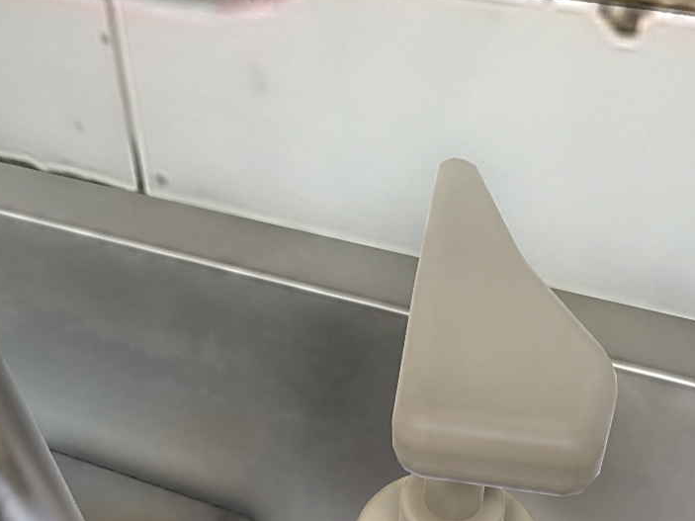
Query: does the point at (480, 39) sit closer to the lens than the point at (226, 211) does
Write 1 for yes and 0 for no.
Result: 1
Query: Checking: how far is the point at (478, 448) from my camera right now, in cm?
Result: 7.6 centimeters
Query: Find the depth of the point at (171, 406). Give it in cm.
Result: 23.8 centimeters
